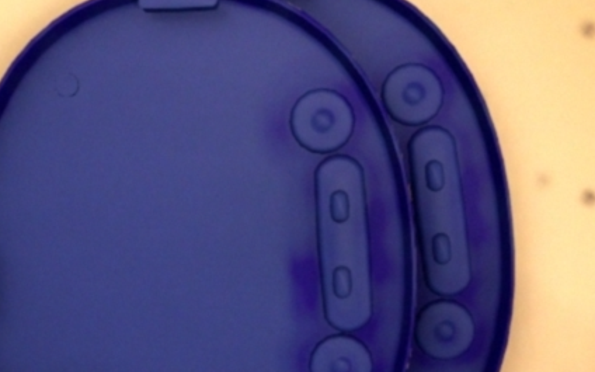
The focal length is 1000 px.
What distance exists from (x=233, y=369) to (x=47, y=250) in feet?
0.107

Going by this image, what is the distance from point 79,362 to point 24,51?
46 millimetres

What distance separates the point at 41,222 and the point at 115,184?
0.012 m

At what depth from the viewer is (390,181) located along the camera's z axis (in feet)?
0.478

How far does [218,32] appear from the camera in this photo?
146 mm

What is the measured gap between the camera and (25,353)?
146 millimetres

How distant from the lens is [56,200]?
0.146 meters

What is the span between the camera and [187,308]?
0.480ft

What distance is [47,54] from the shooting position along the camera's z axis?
0.145 metres

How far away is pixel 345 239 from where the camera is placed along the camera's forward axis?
0.144 meters

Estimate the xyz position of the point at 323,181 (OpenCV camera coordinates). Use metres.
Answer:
(0.004, -0.001, 0.144)

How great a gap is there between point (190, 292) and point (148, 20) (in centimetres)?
4.0

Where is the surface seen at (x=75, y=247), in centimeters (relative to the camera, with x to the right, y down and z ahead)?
(-3.3, 0.9, 14.6)

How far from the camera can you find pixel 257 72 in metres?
0.146

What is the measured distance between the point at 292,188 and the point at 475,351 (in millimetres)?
38

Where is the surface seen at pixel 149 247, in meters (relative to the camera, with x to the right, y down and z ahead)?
(-0.022, 0.009, 0.146)

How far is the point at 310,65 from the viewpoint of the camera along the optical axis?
5.73 inches

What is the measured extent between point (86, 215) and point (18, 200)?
10 mm
